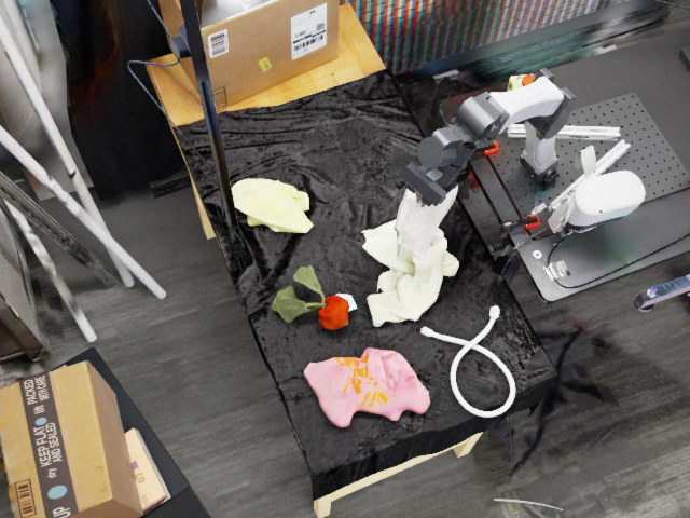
Query: How much extra distance from the camera does point (283, 173) have compared with the white rounded equipment at (619, 191)?
Result: Depth difference is 1.1 ft.
Query: Let me check the distance from the white tube at (78, 313) to the pale yellow cloth at (258, 200).
Result: The distance is about 3.4 ft.
Query: How much deeper does the white tube at (78, 313) sit in the image than point (22, 381)?
Result: Depth difference is 2.8 ft.
Query: What's the camera's distance to the pale yellow cloth at (258, 200)?
Result: 6.5 ft.
Query: Give me the depth of the closed cardboard box at (50, 438).
Result: The camera is 5.9 ft from the closed cardboard box at (50, 438).
Query: Tell me: point (124, 256) or point (449, 366), which is nearer the camera?
Result: Looks like point (449, 366).
Query: How far off is point (113, 2) from whoever took this picture?
Result: Depth: 7.2 ft.
